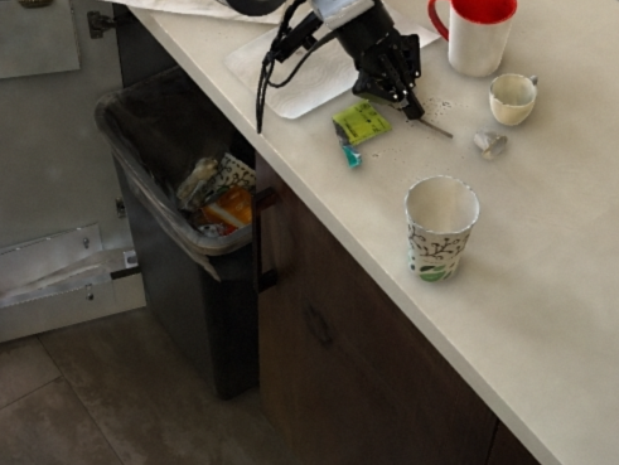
The real-world distance between the small white cup at [514, 96] and point [395, 344] is approximately 0.38 m.
Going straight from the paper cup at [448, 228] to point [464, 420] covers 0.24 m.
The segment joining point [538, 275] and point [146, 266] has a length of 1.04 m.
The camera is separated from the paper cup at [448, 228] by 1.54 m.
